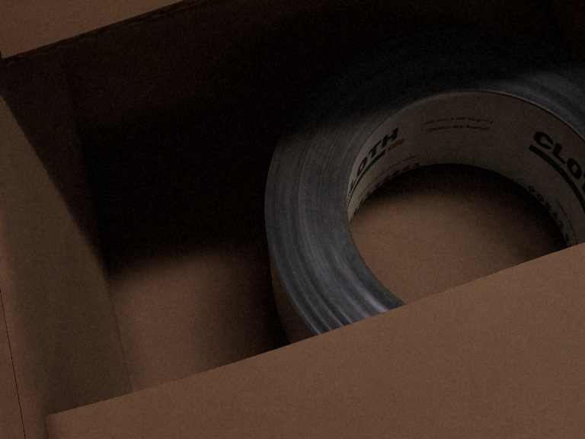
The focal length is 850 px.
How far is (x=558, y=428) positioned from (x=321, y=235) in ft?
0.369

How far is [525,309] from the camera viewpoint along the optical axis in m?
0.178

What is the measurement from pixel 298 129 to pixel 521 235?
99 millimetres

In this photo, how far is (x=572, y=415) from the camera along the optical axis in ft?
0.550

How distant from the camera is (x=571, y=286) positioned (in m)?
0.180

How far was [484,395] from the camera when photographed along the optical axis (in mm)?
170

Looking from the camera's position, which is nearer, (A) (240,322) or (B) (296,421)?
(B) (296,421)

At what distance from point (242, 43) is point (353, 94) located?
0.091 meters

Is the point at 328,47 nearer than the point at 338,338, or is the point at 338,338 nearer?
the point at 338,338

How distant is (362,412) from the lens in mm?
171

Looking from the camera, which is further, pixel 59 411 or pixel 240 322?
pixel 240 322

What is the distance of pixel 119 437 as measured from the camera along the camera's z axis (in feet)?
0.566

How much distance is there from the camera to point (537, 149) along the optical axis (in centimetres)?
30.1

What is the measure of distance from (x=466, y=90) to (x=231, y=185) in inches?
3.90

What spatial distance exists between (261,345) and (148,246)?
5.9cm

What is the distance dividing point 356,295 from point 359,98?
70mm

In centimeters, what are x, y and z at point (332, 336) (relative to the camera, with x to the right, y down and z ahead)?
(0.8, 2.4, 17.7)

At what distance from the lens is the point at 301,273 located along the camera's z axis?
0.259 metres

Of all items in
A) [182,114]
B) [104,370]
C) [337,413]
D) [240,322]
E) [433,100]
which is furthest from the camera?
[182,114]

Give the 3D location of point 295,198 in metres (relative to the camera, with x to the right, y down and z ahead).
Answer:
(0.001, -0.007, 0.270)

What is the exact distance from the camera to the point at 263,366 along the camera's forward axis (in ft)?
0.577

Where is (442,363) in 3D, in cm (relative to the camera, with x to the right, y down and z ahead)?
(3.1, 2.9, 17.4)

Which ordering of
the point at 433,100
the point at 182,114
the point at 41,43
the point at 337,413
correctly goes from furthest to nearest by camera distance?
the point at 182,114 > the point at 433,100 > the point at 41,43 > the point at 337,413
